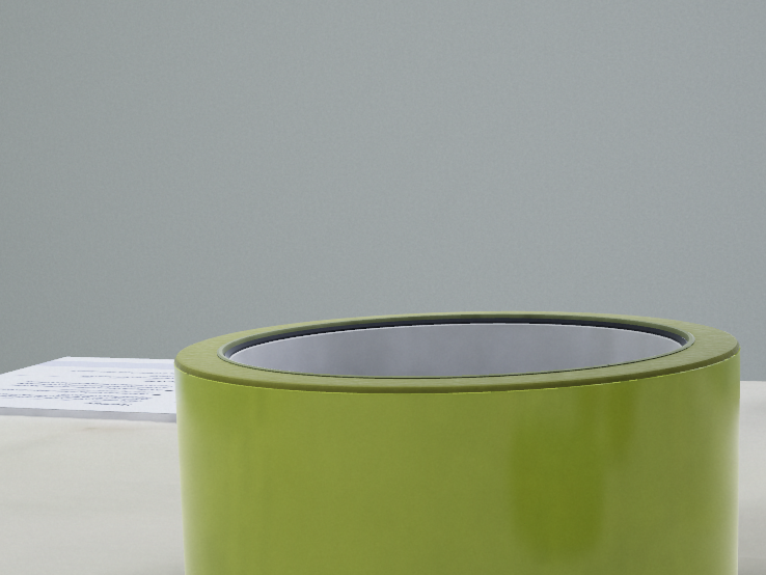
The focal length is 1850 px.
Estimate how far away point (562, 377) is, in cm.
28.1
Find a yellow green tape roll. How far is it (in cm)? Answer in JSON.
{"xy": [578, 547], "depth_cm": 28.5}
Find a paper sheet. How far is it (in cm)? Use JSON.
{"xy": [127, 376], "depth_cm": 61.1}
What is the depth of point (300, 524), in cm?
29.0
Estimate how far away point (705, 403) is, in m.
0.29
